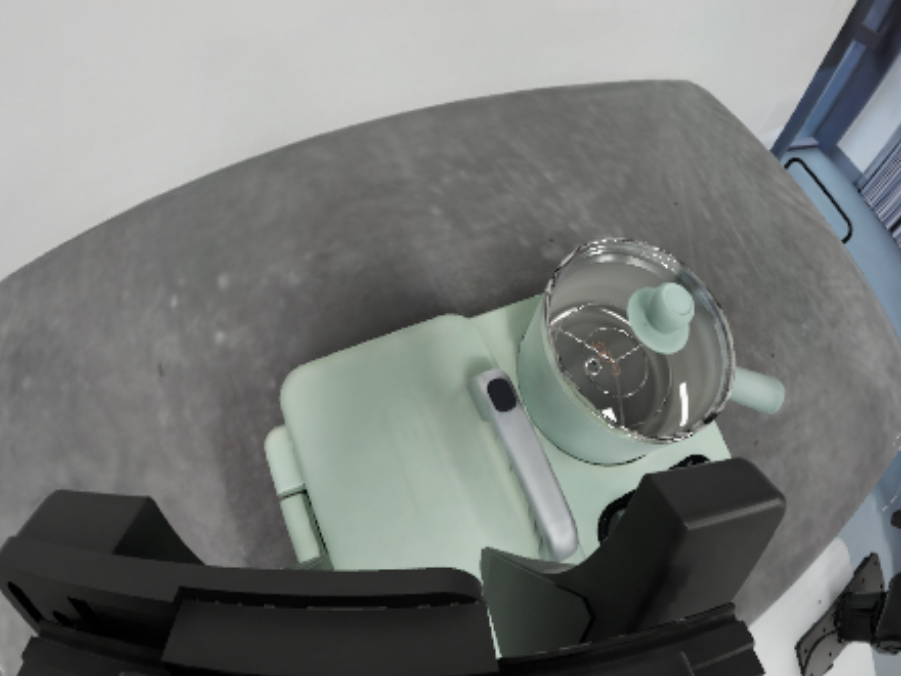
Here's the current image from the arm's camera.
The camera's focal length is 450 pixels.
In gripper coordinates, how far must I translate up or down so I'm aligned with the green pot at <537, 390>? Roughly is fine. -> 1 inch down.
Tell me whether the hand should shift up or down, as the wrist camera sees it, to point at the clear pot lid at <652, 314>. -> Up.
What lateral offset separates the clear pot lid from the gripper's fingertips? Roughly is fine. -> 6 inches to the right.
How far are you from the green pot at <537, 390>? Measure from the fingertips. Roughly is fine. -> 8 inches.
